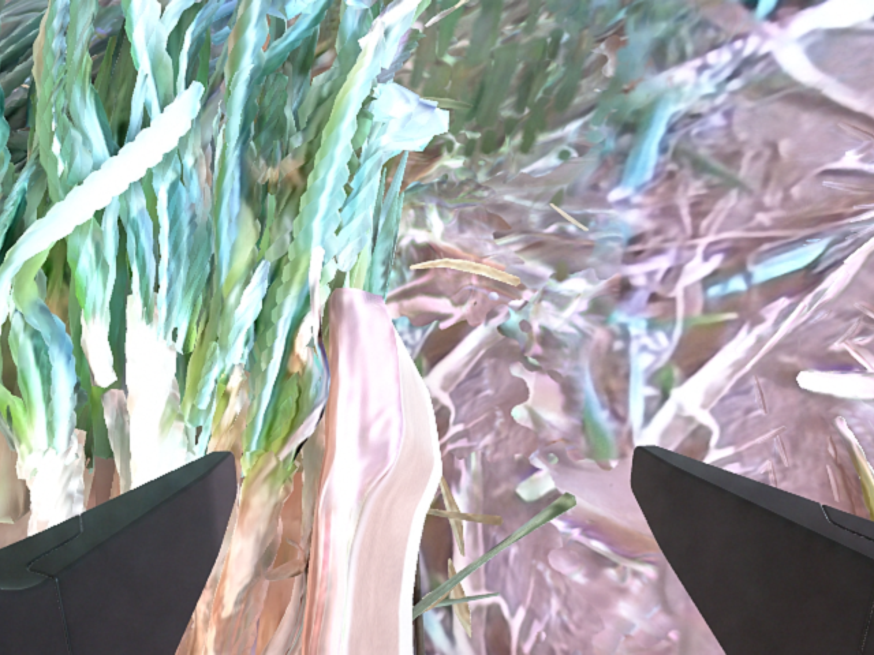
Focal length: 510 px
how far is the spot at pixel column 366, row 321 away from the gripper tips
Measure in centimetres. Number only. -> 13.8
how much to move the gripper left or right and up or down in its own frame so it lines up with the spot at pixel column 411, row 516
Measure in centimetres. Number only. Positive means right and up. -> 0.3, -12.8
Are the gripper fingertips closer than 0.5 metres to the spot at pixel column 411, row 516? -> yes
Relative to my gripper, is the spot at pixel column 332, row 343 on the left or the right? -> left
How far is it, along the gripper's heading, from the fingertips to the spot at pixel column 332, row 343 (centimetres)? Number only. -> 13.5
